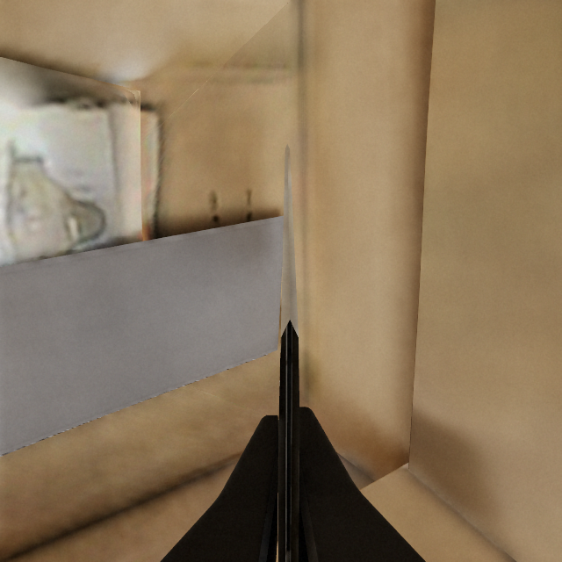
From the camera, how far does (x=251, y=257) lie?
307mm

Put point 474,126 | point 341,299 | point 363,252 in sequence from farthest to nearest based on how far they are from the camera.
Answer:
point 341,299 > point 363,252 > point 474,126

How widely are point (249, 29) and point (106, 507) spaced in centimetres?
28.4

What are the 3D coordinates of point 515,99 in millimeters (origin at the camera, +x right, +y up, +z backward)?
(86, 67, -193)

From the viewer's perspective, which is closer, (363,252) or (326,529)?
(326,529)

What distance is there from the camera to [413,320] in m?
0.28

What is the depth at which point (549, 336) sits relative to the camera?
0.21 m

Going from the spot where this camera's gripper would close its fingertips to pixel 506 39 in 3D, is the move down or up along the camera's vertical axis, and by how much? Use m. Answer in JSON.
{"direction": "up", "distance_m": 0.121}

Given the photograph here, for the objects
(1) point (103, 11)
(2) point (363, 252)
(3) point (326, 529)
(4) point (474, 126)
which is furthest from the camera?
(2) point (363, 252)

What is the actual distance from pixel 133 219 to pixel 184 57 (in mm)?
85

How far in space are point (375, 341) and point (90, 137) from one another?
0.615ft

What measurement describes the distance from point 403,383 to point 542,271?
0.383 feet

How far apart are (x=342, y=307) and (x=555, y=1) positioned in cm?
19.4

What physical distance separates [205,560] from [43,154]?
204mm

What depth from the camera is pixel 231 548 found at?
6.7 centimetres

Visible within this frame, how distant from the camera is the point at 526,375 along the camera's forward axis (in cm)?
22.2

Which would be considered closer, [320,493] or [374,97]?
[320,493]

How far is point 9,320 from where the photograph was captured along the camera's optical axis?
229mm

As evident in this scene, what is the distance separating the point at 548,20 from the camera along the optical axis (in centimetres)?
17.9

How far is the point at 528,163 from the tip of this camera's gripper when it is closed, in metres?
0.14

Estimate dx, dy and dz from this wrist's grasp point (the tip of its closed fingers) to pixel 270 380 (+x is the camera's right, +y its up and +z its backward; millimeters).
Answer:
(-8, -35, -247)

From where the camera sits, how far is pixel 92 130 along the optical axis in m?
0.24

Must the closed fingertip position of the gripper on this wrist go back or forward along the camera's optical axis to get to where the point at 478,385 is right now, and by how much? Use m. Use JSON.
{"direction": "forward", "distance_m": 0.127}

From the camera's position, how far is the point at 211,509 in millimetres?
76

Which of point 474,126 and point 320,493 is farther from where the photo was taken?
point 474,126

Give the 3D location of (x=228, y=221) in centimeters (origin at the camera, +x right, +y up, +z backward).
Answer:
(-3.0, 3.4, -30.6)

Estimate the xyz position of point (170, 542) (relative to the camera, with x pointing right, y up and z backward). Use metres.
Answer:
(-0.062, -0.147, -0.297)
